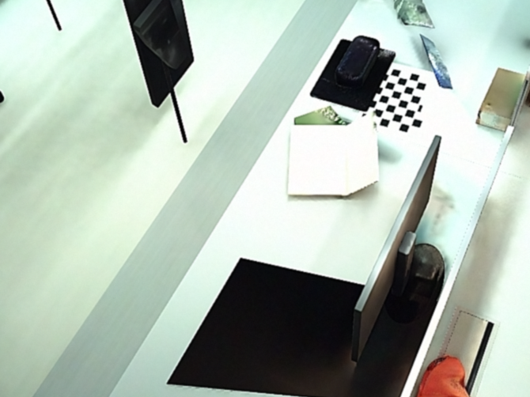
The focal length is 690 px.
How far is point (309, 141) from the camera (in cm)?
230.8
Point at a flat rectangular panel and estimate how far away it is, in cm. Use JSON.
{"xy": [463, 349], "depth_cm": 186.4}
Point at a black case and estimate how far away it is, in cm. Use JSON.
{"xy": [369, 51], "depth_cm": 246.9}
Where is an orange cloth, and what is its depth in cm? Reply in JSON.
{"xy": [438, 384], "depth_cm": 180.1}
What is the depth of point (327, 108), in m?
2.397
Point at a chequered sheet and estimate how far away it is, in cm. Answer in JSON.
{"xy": [407, 107], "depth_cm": 238.6}
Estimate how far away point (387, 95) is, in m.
2.430
